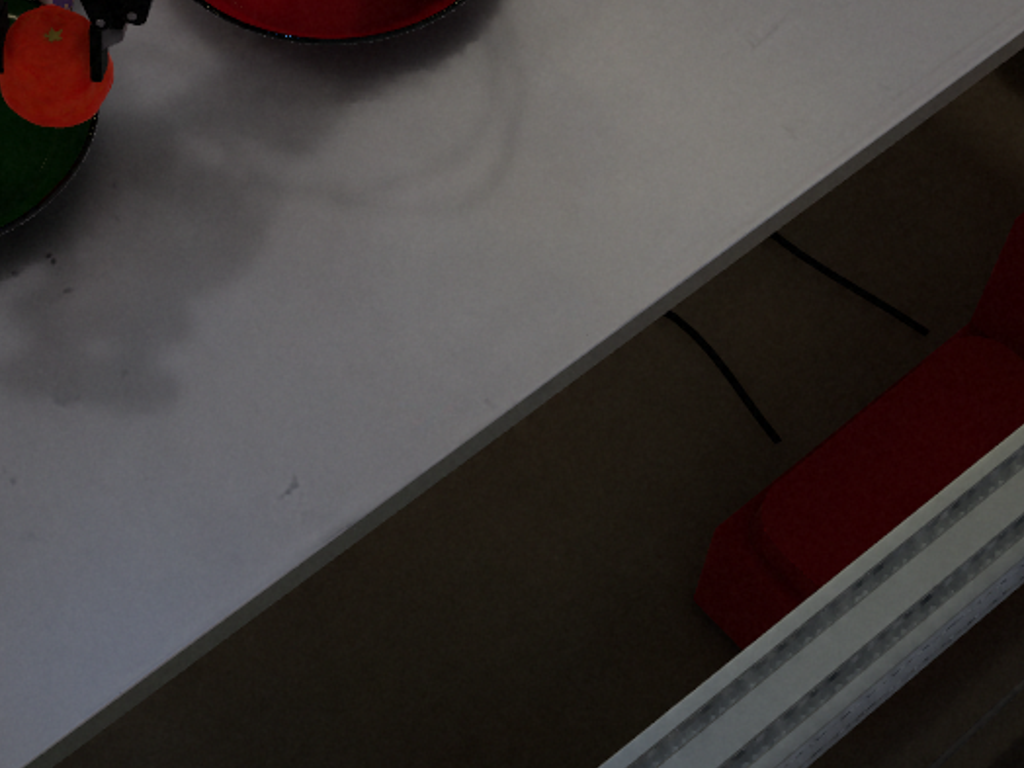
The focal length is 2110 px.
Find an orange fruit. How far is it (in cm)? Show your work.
Position in the image: (40, 53)
Endpoints: (47, 126), (67, 10)
Size in the image = √((67 - 47)² + (126 - 10)²) = 118 px
Physical size ≈ 6.9 cm
Depth = focal length × physical size / size in the image = 2110 × 6.9 / 118 = 123.4 cm
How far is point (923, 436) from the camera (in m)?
1.669
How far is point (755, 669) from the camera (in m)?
1.193
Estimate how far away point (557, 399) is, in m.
1.863
